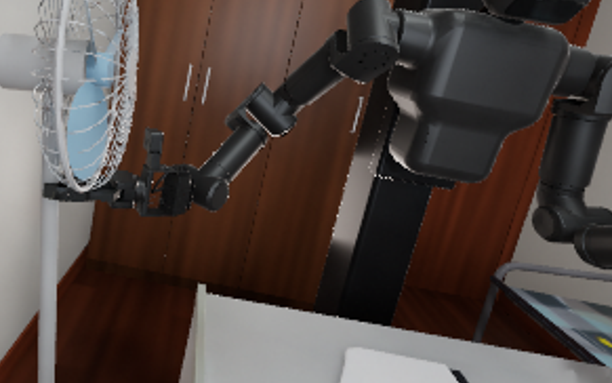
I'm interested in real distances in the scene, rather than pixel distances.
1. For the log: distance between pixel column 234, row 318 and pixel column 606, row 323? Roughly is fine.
1.2 meters
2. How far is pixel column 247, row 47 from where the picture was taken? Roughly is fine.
1.7 meters
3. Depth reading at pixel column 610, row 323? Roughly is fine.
1.5 meters
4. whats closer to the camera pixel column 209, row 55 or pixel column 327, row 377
pixel column 327, row 377
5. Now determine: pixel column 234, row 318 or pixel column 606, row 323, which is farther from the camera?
pixel column 606, row 323
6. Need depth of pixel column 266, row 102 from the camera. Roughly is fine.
0.9 meters
